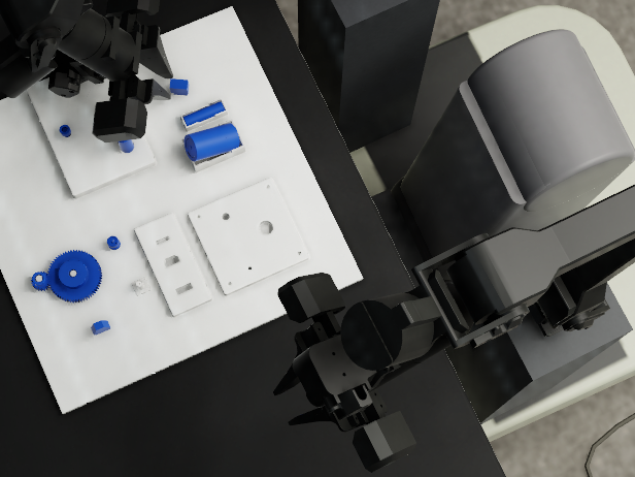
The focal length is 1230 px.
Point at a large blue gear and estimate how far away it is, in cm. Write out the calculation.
Pixel: (68, 260)
Edge pixels: (55, 295), (93, 257)
Size in pixels = √((93 − 55)² + (295 − 257)²) = 54 px
Real size ≈ 6.2 cm
Distance = focal length × real size ÷ size in pixels = 1230 × 6.2 ÷ 54 = 141.2 cm
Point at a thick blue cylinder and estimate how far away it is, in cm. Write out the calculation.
Pixel: (215, 144)
Edge pixels: (185, 149), (237, 134)
Size in pixels = √((237 − 185)² + (149 − 134)²) = 54 px
Real size ≈ 6.4 cm
Distance = focal length × real size ÷ size in pixels = 1230 × 6.4 ÷ 54 = 145.8 cm
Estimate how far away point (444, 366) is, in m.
1.47
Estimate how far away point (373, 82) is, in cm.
179.2
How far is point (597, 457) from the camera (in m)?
2.28
